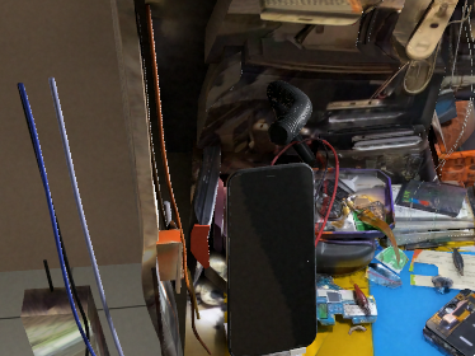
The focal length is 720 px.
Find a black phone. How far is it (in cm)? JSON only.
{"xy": [267, 300], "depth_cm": 65.9}
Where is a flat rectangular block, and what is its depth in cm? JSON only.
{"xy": [403, 216], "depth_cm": 83.6}
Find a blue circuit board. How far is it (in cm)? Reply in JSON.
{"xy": [325, 312], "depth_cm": 76.3}
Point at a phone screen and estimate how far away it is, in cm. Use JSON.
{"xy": [465, 324], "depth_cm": 74.7}
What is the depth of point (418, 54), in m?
0.782
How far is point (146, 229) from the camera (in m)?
0.575
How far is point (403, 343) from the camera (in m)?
0.744
